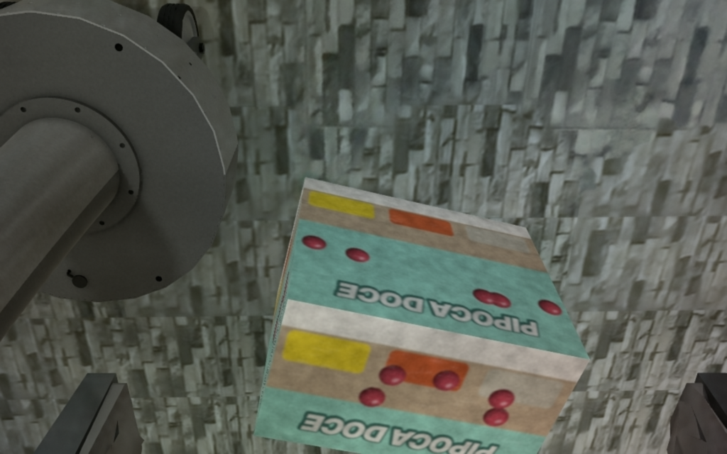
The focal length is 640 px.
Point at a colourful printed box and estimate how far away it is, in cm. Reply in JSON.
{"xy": [424, 333], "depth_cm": 110.8}
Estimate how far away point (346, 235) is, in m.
1.30
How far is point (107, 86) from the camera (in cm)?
102.9
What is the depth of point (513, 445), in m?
1.25
